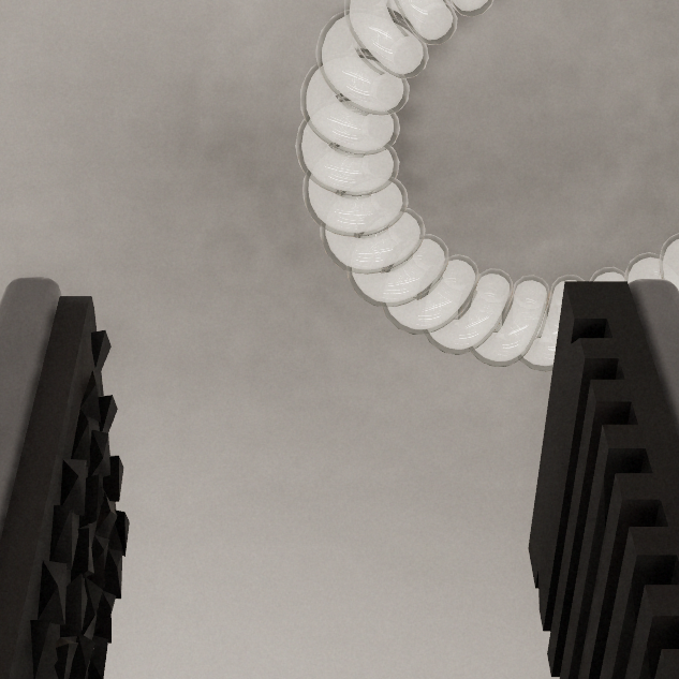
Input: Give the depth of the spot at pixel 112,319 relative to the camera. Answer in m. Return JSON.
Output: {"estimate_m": 0.149}
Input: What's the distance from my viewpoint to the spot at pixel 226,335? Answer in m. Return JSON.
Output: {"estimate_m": 0.150}
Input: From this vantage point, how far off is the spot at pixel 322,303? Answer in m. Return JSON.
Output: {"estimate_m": 0.148}
